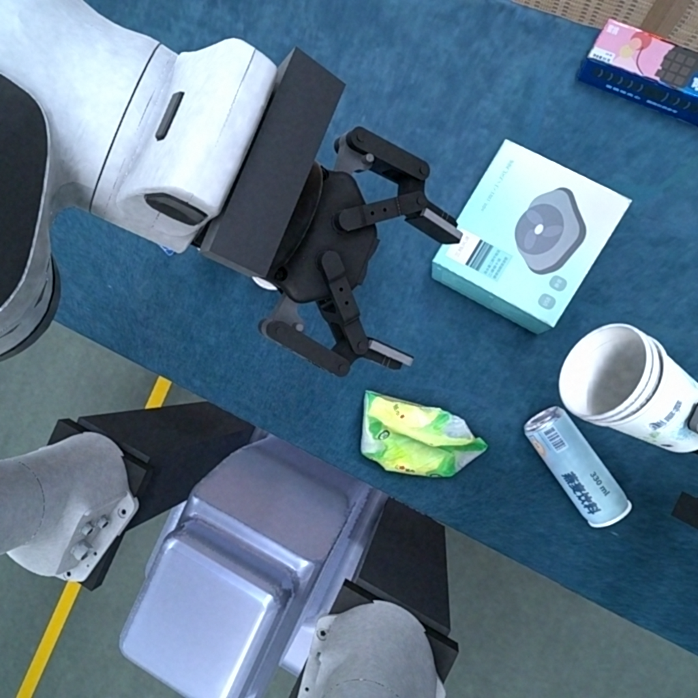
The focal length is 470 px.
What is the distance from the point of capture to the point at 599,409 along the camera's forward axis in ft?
1.190

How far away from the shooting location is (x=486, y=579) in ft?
4.366

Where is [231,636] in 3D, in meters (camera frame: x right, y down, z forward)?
(-0.163, 0.400, 0.652)

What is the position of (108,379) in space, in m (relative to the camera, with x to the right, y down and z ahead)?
(-0.813, 0.102, 1.582)

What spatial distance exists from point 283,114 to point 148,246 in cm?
62.4

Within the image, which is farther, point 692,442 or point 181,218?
point 692,442

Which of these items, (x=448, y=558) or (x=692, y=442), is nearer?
(x=692, y=442)

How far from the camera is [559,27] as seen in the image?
64.1cm

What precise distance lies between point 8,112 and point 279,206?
9.9 cm

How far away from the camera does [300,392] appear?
0.682 metres

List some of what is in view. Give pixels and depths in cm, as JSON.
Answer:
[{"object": "paper cup", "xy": [595, 403], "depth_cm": 36.5}, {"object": "light blue drink can", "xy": [600, 511], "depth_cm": 55.3}, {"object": "teal green product box", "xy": [549, 229], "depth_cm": 54.2}]

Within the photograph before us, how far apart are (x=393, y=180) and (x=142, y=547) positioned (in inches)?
62.75

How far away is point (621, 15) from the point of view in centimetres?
100.4

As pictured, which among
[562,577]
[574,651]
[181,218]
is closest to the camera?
[181,218]

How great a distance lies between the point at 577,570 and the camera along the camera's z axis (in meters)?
0.603

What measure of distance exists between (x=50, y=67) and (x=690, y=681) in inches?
68.95

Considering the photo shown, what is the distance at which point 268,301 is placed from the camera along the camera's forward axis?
2.290ft

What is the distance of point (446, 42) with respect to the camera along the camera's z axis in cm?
66.9
